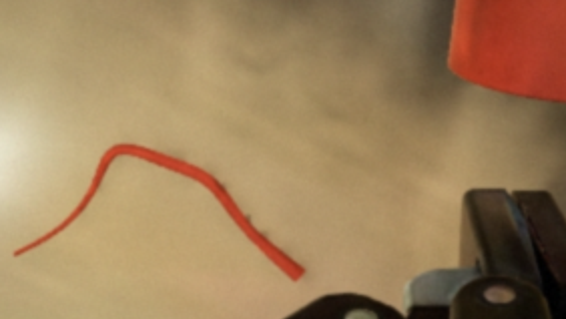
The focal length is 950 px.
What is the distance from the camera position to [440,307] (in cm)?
12.9

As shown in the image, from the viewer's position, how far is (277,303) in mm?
221

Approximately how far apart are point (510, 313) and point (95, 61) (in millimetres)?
120

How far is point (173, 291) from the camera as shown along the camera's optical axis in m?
0.22

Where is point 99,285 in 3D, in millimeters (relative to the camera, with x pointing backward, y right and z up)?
(-223, -42, -29)

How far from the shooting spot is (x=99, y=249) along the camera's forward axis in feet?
0.72

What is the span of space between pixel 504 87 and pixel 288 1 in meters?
0.05

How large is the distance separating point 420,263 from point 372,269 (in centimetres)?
1.1

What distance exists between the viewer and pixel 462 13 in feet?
0.56

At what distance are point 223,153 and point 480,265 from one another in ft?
0.28

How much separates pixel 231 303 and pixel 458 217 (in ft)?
0.18

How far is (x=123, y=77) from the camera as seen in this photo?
20.6cm

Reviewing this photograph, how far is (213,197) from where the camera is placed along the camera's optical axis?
214 millimetres

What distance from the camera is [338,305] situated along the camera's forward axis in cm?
11.9

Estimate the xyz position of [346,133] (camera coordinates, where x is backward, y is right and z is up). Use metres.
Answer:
(-0.206, 0.014, 0.006)

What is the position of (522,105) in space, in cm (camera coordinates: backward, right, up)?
(-20.0, 5.1, 1.2)

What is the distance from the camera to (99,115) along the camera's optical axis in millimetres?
210
